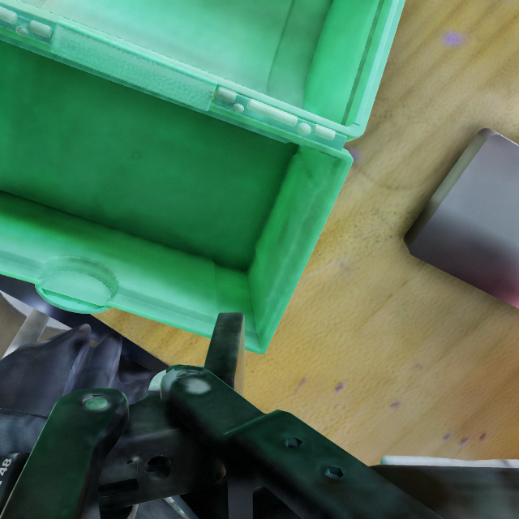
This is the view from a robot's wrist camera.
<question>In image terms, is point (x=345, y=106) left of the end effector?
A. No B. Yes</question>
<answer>B</answer>
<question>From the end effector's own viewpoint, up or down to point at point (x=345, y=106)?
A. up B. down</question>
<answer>A</answer>
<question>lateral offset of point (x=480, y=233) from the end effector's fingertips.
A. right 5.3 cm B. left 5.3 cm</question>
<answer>A</answer>
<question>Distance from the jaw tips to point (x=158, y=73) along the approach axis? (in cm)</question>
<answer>1.2 cm</answer>
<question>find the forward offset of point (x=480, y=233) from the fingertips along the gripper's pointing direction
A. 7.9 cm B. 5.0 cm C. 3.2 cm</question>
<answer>A</answer>
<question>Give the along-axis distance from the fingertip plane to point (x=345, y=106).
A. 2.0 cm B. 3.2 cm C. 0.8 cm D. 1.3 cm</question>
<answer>B</answer>
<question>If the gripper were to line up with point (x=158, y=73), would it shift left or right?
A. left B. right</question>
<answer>A</answer>
